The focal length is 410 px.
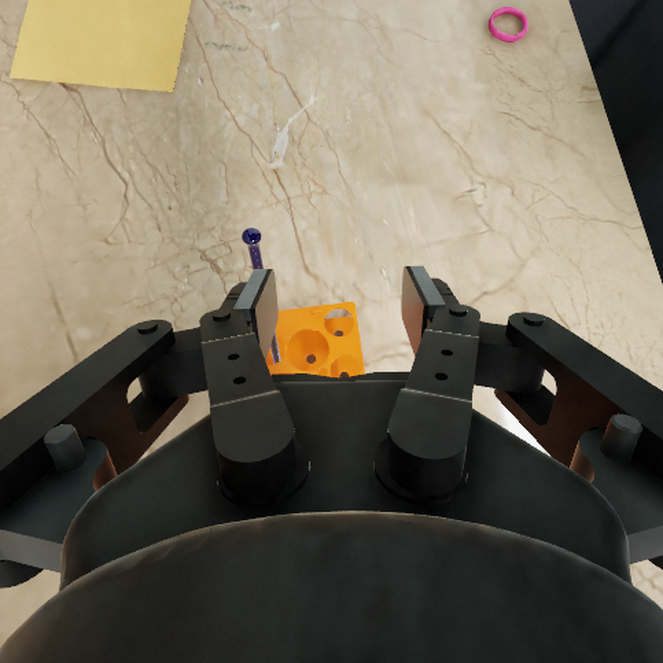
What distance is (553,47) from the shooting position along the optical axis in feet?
1.367

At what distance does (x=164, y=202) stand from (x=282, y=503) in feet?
1.253

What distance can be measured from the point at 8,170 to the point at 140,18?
209mm

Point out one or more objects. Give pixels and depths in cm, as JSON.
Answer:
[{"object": "stirring rod", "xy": [251, 235], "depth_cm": 20.6}, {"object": "pink ring", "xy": [497, 33], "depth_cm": 41.3}, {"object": "yellow cloth", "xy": [89, 17], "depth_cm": 43.0}]

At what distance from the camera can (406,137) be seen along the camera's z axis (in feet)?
1.295

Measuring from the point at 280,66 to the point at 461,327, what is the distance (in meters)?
0.419

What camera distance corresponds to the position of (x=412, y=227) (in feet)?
1.226

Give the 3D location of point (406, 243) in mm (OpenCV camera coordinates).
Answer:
(69, -80, 370)

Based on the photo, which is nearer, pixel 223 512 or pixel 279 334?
pixel 223 512

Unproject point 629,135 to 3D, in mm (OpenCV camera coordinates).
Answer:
(484, -319, 655)

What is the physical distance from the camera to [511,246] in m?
0.368

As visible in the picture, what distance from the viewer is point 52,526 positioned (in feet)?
0.221

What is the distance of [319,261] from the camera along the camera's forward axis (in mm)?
367

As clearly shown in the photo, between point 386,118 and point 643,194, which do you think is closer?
point 386,118

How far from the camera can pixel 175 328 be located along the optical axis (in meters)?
0.355

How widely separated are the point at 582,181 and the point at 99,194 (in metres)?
0.454

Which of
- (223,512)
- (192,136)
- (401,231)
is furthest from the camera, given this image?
(192,136)

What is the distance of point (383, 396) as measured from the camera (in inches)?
3.29
